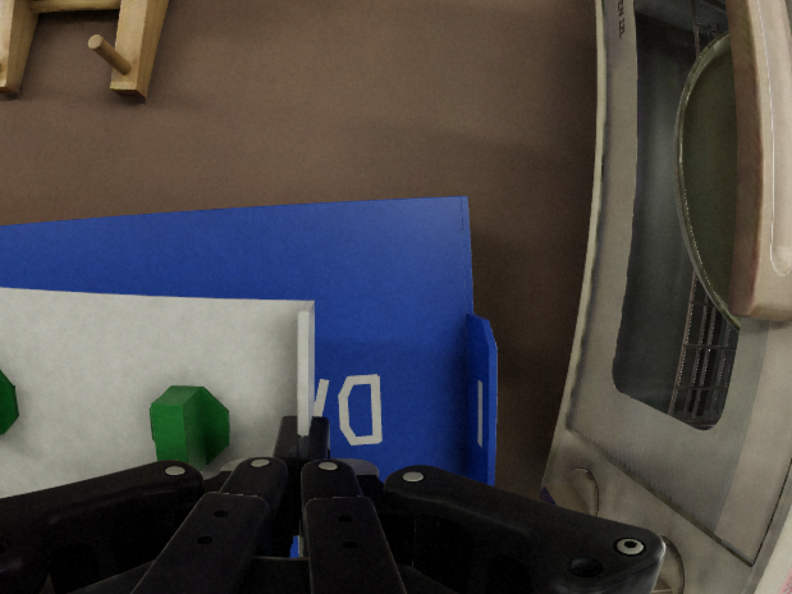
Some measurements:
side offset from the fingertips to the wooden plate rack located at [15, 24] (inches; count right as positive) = -8.1
